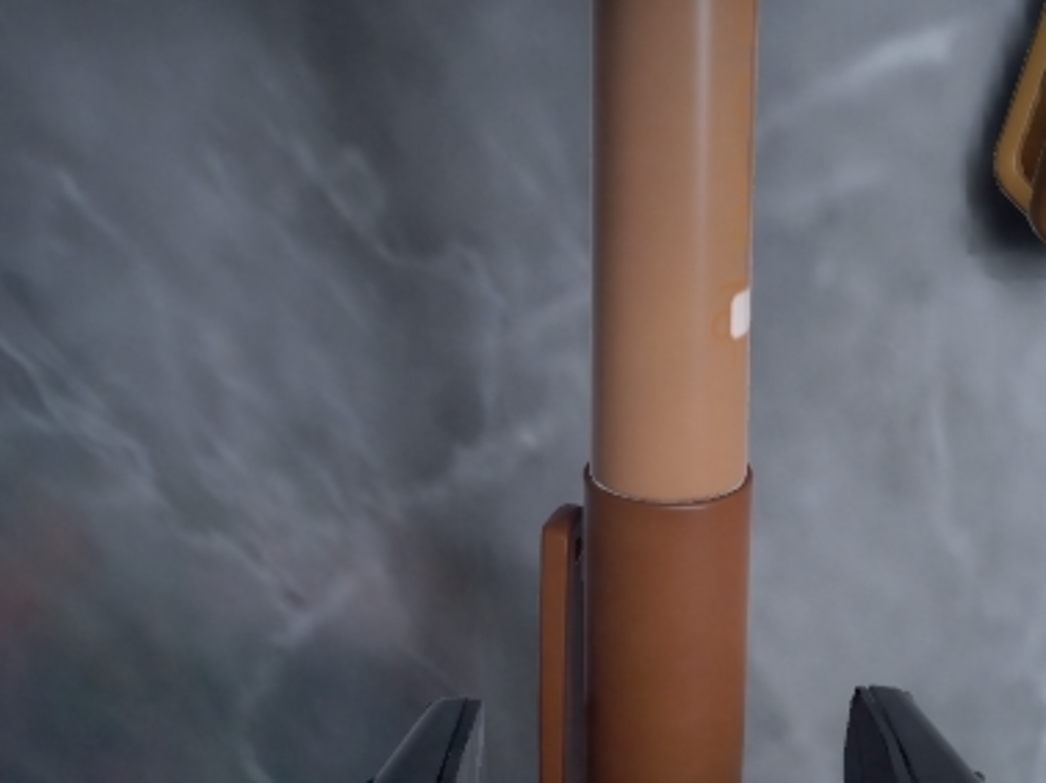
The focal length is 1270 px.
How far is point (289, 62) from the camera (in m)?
0.13
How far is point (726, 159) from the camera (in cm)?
8.4
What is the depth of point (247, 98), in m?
0.13
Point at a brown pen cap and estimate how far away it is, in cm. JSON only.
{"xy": [671, 734], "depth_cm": 10.0}
